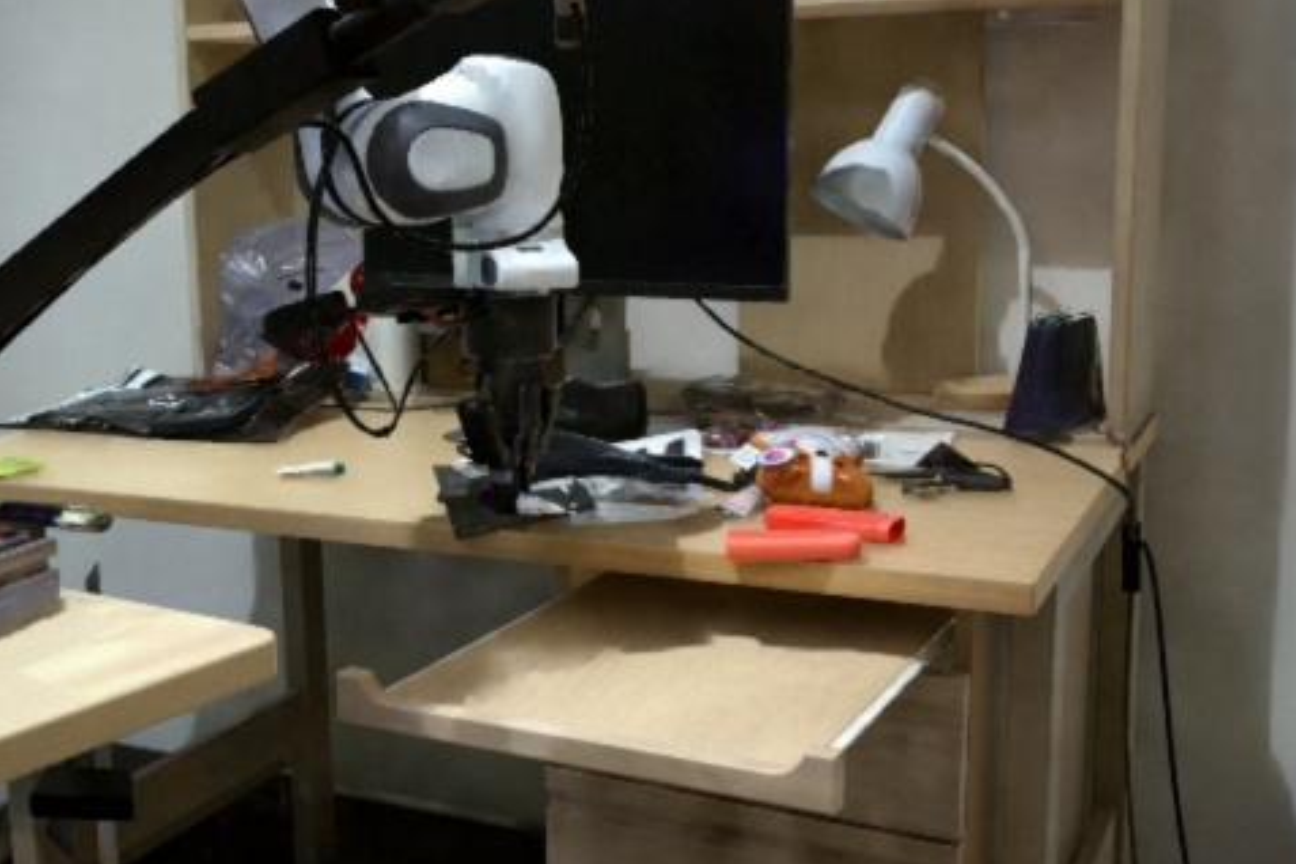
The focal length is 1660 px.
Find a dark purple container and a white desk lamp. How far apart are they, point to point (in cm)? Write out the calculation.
Dark purple container: pixel (1071, 376), depth ≈ 176.0 cm
White desk lamp: pixel (892, 177), depth ≈ 182.1 cm
Gap across the image ≈ 28.0 cm
Depth gap = 182.1 - 176.0 = 6.1 cm
Distance = √(gap across the image² + depth gap²) = √(28.0² + 6.1²) = 28.7 cm
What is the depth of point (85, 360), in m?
2.694
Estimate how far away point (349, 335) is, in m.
2.242
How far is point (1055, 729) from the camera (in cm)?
142.3
